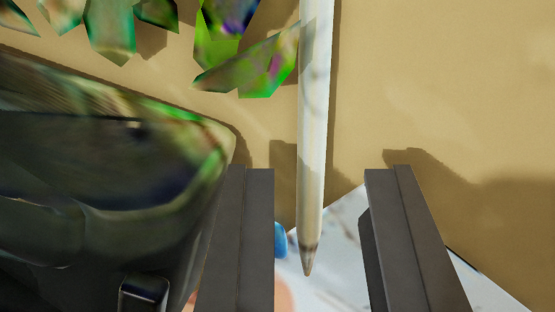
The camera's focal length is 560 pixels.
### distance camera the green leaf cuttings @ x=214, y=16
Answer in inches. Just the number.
5.0

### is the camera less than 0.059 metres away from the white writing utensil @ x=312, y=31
no

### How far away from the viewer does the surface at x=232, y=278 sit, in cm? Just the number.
11.8

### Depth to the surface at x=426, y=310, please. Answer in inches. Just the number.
4.5

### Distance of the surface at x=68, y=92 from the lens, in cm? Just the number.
16.2

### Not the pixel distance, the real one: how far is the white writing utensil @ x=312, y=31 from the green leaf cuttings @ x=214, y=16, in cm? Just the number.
2.5

